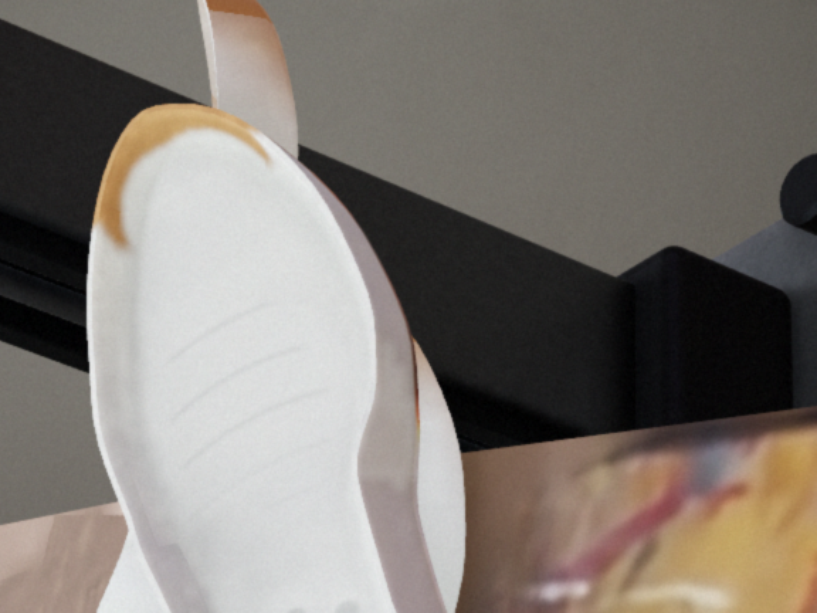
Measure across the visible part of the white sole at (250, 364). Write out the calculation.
Physical size ≈ 9.9 cm
Edges: (90, 384), (413, 345)
Size in pixels = √((413 - 90)² + (384 - 345)²) = 325 px
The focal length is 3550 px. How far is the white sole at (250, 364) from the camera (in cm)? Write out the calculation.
Depth = focal length × physical size / size in pixels = 3550 × 9.9 / 325 = 108.1 cm
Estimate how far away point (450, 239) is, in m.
1.796
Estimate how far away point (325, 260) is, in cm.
103.4
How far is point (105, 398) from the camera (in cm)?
104.6
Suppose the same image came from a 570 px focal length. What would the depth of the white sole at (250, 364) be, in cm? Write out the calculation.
Depth = focal length × physical size / size in pixels = 570 × 9.9 / 325 = 17.4 cm
